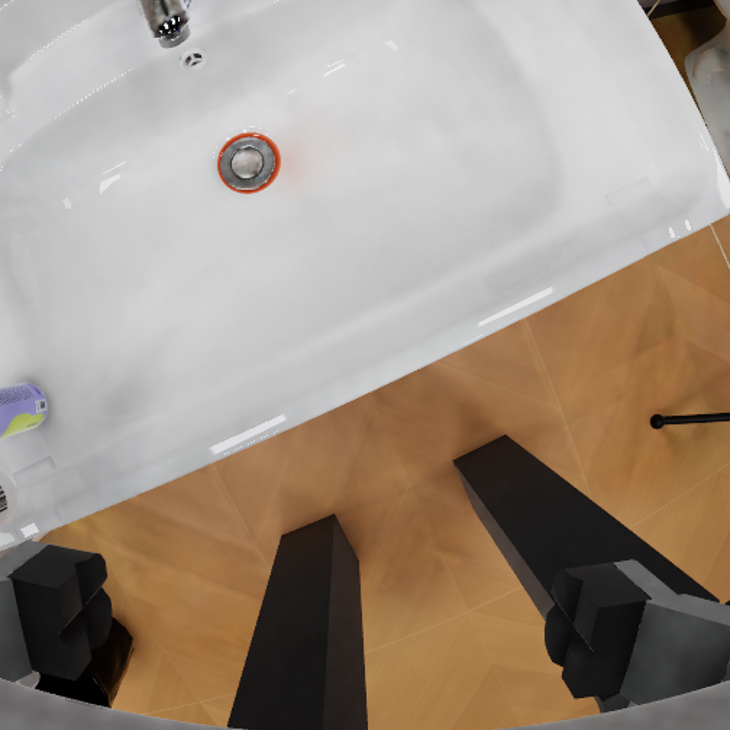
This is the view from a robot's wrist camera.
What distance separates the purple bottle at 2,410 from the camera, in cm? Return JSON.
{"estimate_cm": 35.5}

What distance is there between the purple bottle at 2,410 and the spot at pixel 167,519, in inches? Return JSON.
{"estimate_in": 37.3}

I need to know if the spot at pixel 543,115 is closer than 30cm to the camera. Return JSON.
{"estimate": false}

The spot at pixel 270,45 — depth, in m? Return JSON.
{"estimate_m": 0.462}

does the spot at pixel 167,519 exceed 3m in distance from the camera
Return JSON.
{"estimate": false}

